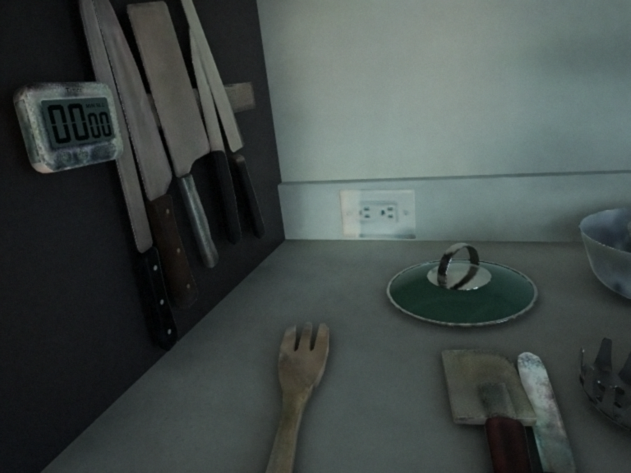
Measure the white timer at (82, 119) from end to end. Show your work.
Physical size ≈ 7.8 cm
Edge pixels: (22, 132), (115, 112)
Apparent size = √((115 − 22)² + (132 − 112)²) = 95 px
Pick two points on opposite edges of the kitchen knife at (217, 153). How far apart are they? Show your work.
Physical size ≈ 26.0 cm
Edge pixels: (193, 34), (236, 244)
Apparent size = √((236 − 193)² + (244 − 34)²) = 214 px
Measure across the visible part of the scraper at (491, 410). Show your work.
Physical size ≈ 6.1 cm
Edge pixels: (453, 418), (530, 403)
Apparent size = √((530 − 453)² + (418 − 403)²) = 78 px
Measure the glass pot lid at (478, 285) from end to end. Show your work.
Physical size ≈ 17.6 cm
Edge pixels: (387, 285), (535, 285)
Apparent size = 535 − 387 = 148 px
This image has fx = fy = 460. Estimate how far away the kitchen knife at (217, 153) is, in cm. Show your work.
Depth = focal length × physical size ÷ apparent size = 460 × 26.0 ÷ 214 = 55.9 cm
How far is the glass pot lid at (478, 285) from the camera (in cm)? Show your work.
Depth = focal length × physical size ÷ apparent size = 460 × 17.6 ÷ 148 = 54.7 cm
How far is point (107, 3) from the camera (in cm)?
40.8
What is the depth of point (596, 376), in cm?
38.4
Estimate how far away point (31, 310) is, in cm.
36.5
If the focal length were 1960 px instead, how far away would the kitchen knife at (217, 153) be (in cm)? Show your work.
Depth = focal length × physical size ÷ apparent size = 1960 × 26.0 ÷ 214 = 238.1 cm
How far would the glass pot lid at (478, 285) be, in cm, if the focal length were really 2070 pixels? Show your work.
Depth = focal length × physical size ÷ apparent size = 2070 × 17.6 ÷ 148 = 246.2 cm
